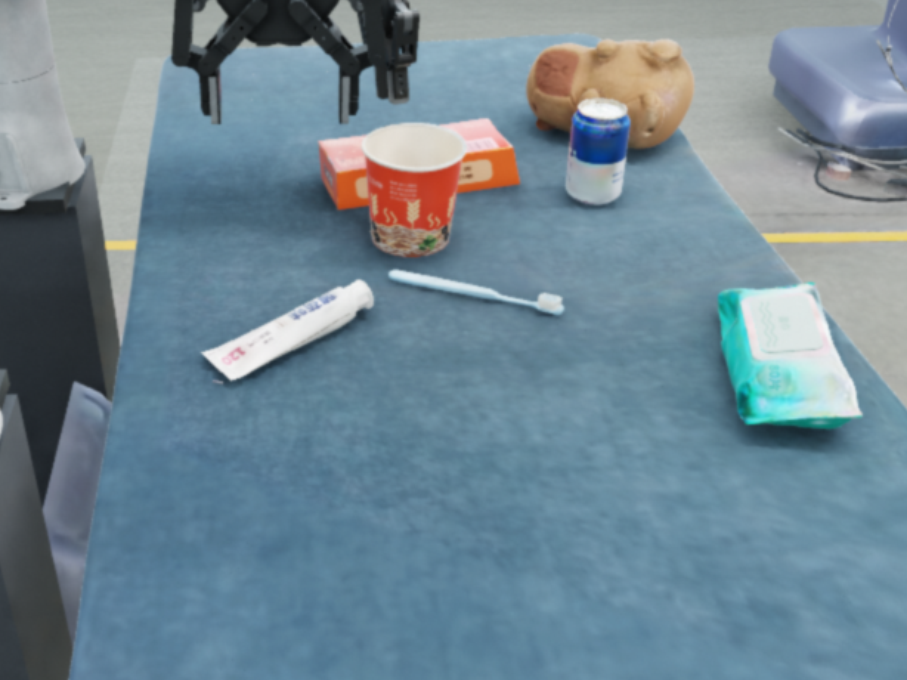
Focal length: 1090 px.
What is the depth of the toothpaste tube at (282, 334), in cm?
108.3
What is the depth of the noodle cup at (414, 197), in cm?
122.7
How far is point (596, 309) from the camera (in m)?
1.102
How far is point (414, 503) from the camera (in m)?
0.875
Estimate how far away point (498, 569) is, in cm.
81.5
